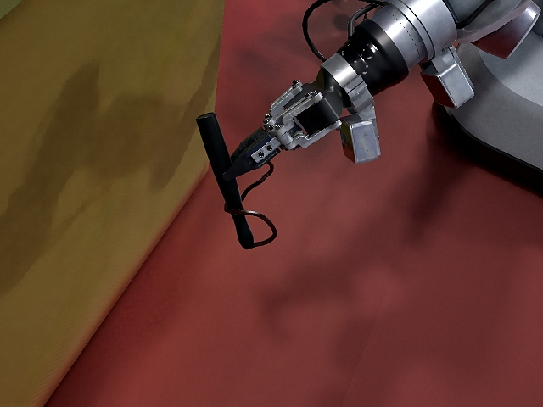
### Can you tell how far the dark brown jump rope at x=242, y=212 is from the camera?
~556 mm.

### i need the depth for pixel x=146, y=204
~969 mm.

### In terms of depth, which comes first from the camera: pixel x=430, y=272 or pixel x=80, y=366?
Pixel x=80, y=366.

